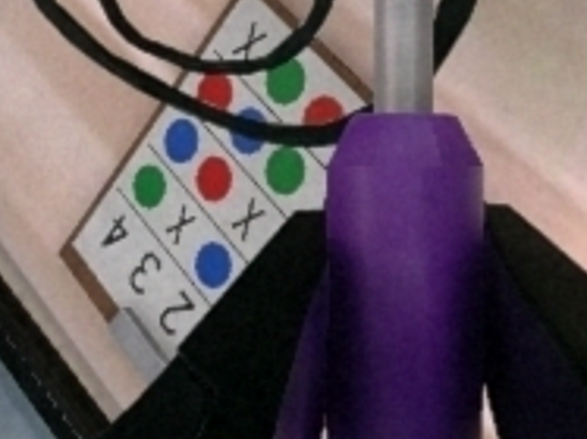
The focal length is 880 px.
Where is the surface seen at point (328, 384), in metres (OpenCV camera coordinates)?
(0.004, 0.019, 0.102)

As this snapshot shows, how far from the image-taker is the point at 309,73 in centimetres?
39.1

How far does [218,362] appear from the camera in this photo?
0.076 meters

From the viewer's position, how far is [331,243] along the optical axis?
0.100 m

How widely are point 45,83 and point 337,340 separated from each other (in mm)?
429

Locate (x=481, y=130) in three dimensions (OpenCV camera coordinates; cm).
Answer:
(7.7, -3.6, 35.1)

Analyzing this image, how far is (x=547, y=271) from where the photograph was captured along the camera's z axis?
0.088 meters

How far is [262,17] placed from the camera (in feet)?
1.331

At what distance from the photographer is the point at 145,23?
1.487ft

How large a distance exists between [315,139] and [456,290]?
0.098 metres

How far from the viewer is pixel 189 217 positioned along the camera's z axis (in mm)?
429

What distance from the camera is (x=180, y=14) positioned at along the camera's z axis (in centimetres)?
44.0

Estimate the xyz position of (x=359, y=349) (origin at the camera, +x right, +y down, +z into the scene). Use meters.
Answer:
(0.007, 0.014, 0.098)

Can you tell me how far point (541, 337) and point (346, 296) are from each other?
0.082 feet

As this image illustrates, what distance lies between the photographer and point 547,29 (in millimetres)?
336
